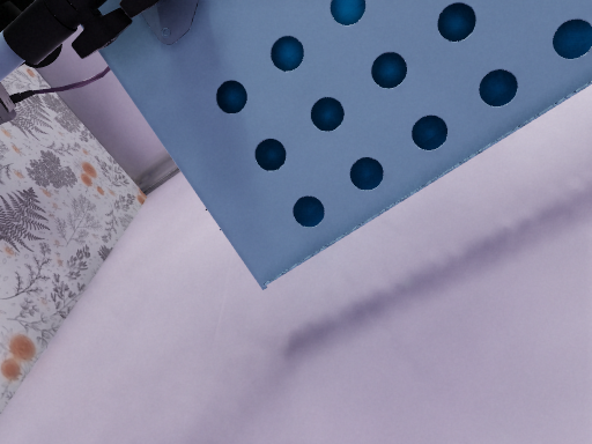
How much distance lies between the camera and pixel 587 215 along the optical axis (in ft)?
0.960

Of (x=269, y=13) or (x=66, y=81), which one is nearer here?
(x=269, y=13)

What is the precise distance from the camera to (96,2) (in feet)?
0.923

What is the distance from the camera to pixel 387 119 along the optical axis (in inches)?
11.74

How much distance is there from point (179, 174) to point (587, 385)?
1.132 metres

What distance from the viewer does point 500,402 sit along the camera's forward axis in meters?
0.232

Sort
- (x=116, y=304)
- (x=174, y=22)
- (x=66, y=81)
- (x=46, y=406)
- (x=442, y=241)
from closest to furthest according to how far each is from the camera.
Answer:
(x=174, y=22), (x=442, y=241), (x=46, y=406), (x=116, y=304), (x=66, y=81)

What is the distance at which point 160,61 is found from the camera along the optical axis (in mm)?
320

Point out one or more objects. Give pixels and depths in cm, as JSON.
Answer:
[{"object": "light blue music stand", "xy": [222, 37], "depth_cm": 30.8}]

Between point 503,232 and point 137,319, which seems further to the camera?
point 137,319

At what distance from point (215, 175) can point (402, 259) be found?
5.87 inches

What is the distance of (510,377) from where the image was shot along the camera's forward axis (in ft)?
0.785

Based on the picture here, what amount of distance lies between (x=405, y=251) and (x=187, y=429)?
0.205 m

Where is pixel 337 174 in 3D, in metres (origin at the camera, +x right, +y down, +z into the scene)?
(0.025, -0.030, 0.312)

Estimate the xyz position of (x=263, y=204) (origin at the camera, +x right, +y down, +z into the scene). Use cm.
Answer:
(-2.1, -1.2, 32.6)

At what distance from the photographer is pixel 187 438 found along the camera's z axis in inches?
13.99

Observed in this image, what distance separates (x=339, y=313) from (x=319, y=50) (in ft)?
0.594

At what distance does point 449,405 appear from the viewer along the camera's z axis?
0.812 feet
